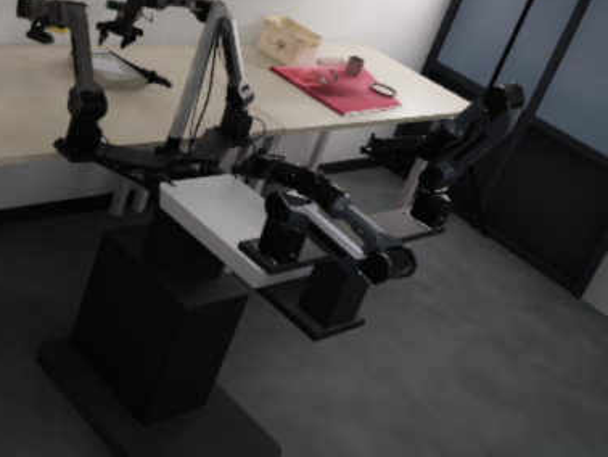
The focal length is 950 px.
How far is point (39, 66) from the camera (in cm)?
311.1
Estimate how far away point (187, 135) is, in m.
2.969
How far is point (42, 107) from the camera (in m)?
2.842
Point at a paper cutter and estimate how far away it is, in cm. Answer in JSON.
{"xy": [113, 78], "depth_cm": 311.7}
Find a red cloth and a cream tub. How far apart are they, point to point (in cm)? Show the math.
Red cloth: pixel (356, 98), depth ≈ 373.7 cm
Cream tub: pixel (301, 42), depth ≈ 383.1 cm
Difference across the image ≈ 31.1 cm
Depth difference = 383.1 - 373.7 = 9.4 cm
Total distance = √(difference across the image² + depth difference²) = √(31.1² + 9.4²) = 32.5 cm
